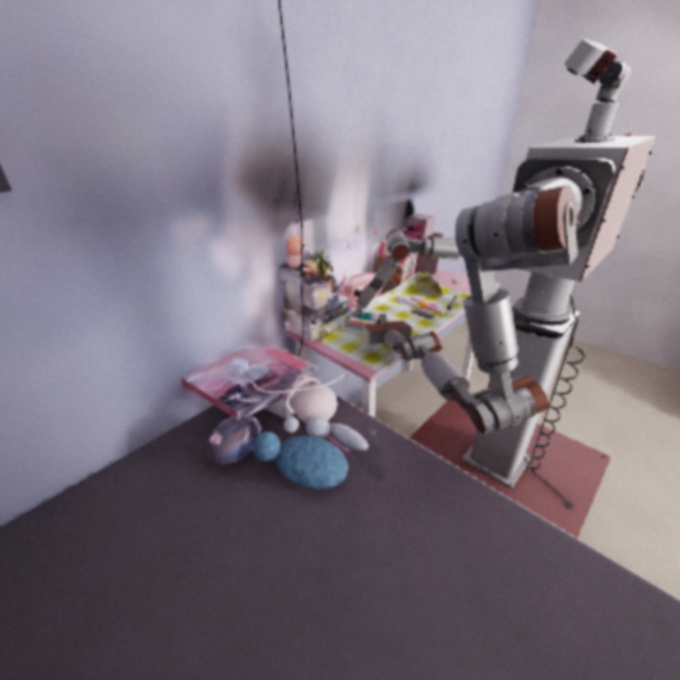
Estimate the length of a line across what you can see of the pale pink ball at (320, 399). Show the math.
Real size ≈ 13.3 cm
Endpoints: (294, 401), (336, 398)
Apparent size = √((336 - 294)² + (401 - 398)²) = 42 px
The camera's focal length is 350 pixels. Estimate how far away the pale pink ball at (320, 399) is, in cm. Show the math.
Distance from the camera = focal length × real size / apparent size = 350 × 13.3 / 42 = 110.8 cm
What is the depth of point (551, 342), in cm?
92.7
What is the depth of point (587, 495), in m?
1.156
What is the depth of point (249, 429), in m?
1.008
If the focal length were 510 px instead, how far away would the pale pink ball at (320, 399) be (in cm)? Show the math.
Distance from the camera = focal length × real size / apparent size = 510 × 13.3 / 42 = 161.5 cm
